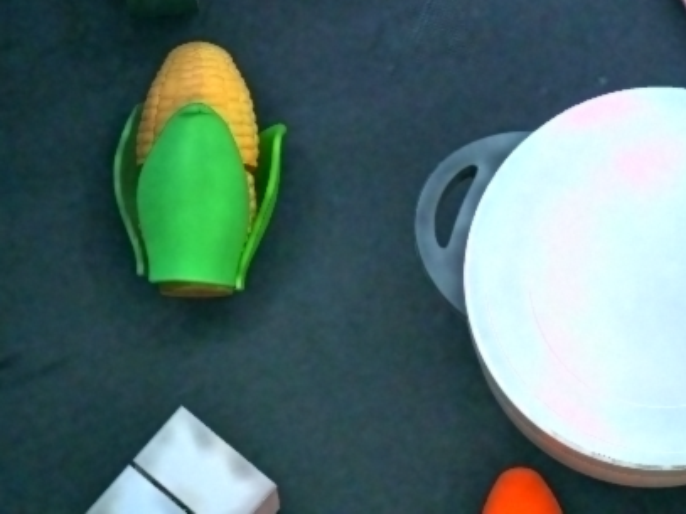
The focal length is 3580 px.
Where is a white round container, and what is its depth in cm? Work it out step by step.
Location: (637, 258)
Opposite edges: (663, 88), (663, 466)
Span in pixels = 466 - 88 = 378 px
True span ≈ 11.5 cm
Depth = focal length * true span / span in pixels = 3580 * 11.5 / 378 = 108.9 cm
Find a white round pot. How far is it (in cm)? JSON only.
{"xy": [489, 159], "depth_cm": 107.9}
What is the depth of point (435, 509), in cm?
109.5
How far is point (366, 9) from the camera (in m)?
1.14
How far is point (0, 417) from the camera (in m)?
1.10
